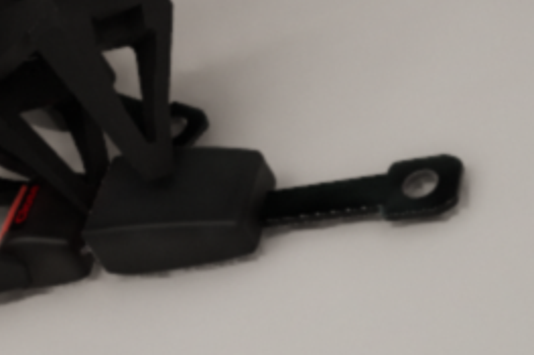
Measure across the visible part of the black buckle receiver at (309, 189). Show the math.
Real size ≈ 15.7 cm
Edge pixels: (87, 221), (464, 167)
Size in the image = sqrt((464 - 87)^2 + (221 - 167)^2) = 381 px
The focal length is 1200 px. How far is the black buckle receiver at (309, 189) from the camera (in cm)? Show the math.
Distance = focal length * real size / size in the image = 1200 * 15.7 / 381 = 49.4 cm
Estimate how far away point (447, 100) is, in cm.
49.9
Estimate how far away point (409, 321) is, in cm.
43.4
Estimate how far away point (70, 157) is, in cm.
61.5
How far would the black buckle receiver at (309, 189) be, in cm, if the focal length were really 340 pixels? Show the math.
Distance = focal length * real size / size in the image = 340 * 15.7 / 381 = 14.0 cm
